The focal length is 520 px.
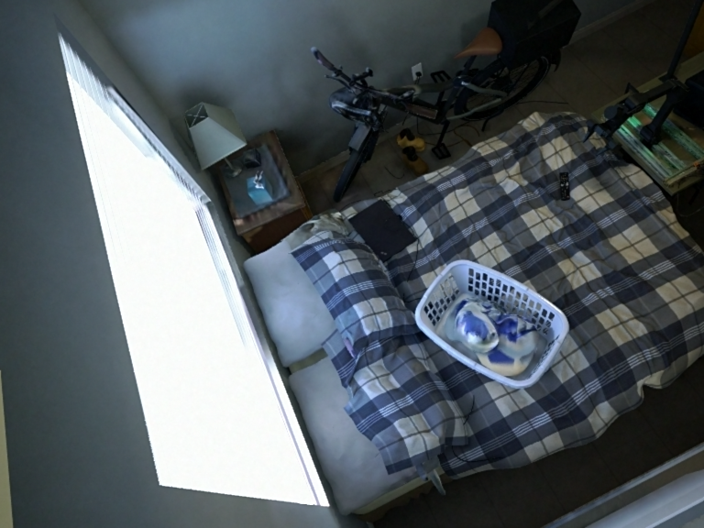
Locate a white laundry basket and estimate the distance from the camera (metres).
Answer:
(461, 273), 2.423 metres

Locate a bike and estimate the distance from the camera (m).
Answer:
(354, 100), 2.796 m

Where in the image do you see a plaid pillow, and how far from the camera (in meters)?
[399,428], 2.109 meters

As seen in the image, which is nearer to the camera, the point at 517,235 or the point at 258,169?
the point at 517,235

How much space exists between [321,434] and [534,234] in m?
1.40

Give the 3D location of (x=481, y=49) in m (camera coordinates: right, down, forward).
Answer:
(0.720, -1.193, 2.892)

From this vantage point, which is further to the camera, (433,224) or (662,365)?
(433,224)

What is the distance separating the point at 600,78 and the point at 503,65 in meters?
1.08

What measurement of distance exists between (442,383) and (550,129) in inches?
59.09

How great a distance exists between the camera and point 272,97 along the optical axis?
3223mm

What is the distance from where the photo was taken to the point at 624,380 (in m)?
2.20

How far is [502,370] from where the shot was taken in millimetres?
2278

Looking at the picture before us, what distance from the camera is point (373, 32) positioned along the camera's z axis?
10.346 feet

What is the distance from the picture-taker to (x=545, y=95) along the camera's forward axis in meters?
3.80

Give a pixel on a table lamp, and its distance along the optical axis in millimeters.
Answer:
[219,126], 2856 millimeters

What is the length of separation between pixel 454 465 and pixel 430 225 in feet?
3.84

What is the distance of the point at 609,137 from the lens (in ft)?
7.68

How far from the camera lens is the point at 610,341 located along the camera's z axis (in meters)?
2.26

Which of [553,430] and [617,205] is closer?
[553,430]

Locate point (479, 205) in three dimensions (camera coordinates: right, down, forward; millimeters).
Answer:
(669, -305, 2727)

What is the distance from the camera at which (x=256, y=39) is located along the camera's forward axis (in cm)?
287.2
